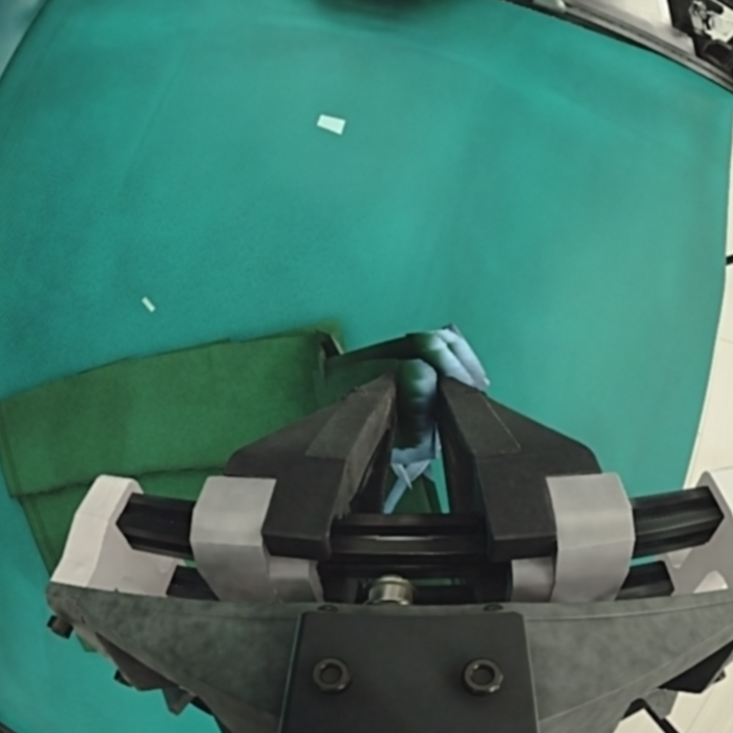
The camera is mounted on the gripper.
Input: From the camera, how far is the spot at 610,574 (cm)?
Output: 6.7 cm
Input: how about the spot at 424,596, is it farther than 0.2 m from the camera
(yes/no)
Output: no
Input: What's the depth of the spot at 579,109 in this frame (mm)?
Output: 296 mm
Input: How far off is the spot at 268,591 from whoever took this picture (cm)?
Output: 7.9 cm
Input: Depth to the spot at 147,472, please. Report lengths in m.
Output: 0.296 m
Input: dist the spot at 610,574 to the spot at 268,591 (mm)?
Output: 61 mm
